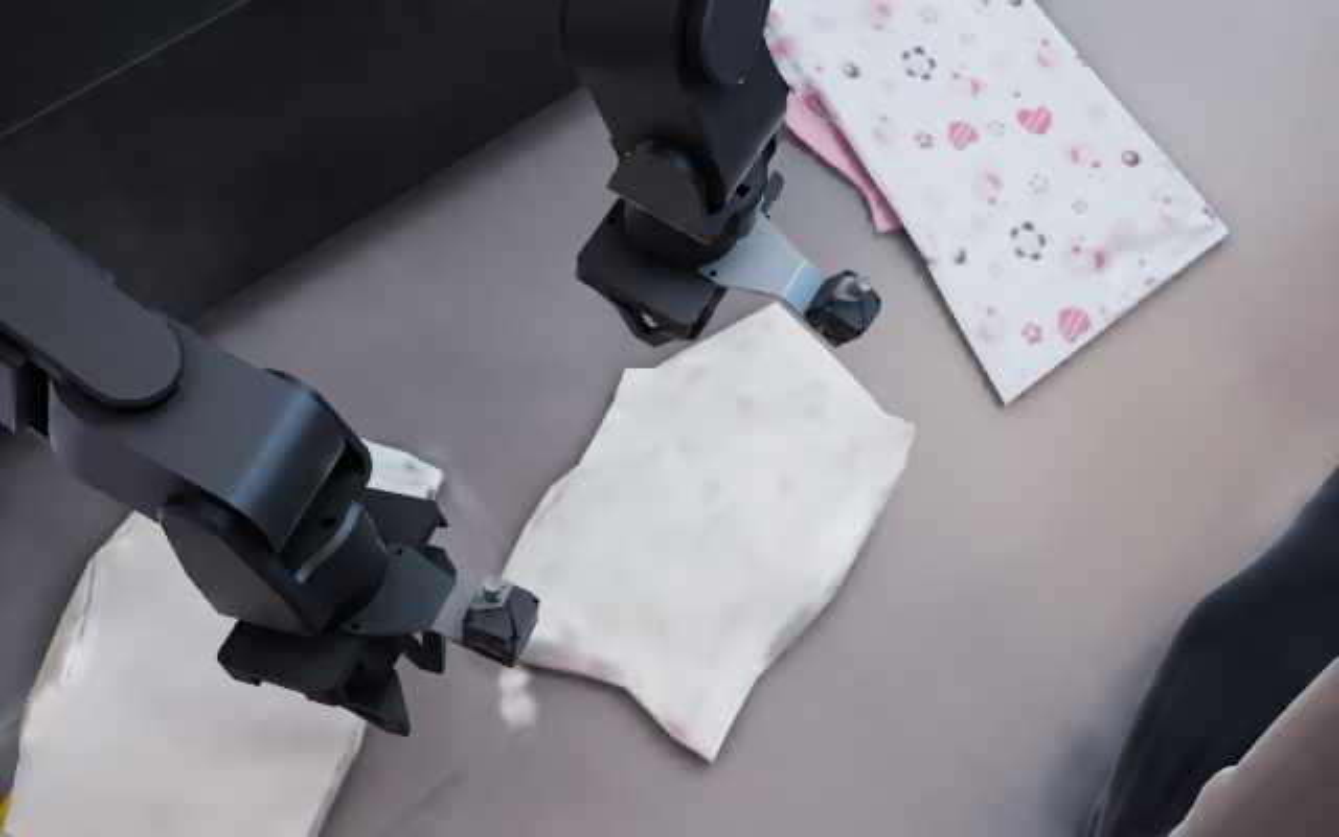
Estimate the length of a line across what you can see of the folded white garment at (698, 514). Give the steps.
True span ≈ 16.0 cm
Edge pixels: (590, 445), (830, 599)
Span in pixels = √((830 - 590)² + (599 - 445)²) = 285 px
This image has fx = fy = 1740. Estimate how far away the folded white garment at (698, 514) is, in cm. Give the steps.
Depth = focal length × true span / span in pixels = 1740 × 16.0 / 285 = 97.7 cm
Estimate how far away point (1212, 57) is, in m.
1.109
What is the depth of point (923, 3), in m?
1.123
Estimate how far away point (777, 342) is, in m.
1.015
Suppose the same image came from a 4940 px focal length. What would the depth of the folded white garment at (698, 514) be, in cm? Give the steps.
Depth = focal length × true span / span in pixels = 4940 × 16.0 / 285 = 277.3 cm
